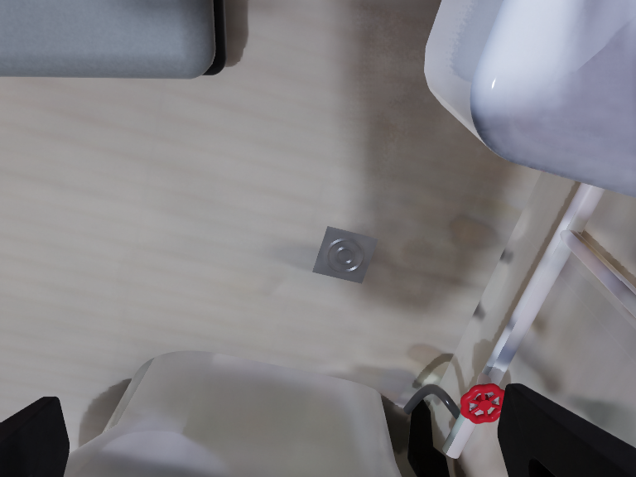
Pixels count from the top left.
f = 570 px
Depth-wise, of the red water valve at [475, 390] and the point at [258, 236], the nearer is the red water valve at [475, 390].
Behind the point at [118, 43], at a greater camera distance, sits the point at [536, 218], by 29.0 centimetres.
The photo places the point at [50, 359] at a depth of 115.5 centimetres.
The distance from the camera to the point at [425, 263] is 109.7 centimetres.
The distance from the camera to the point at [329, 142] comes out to 98.4 centimetres.
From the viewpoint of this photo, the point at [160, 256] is 106.5 centimetres away.
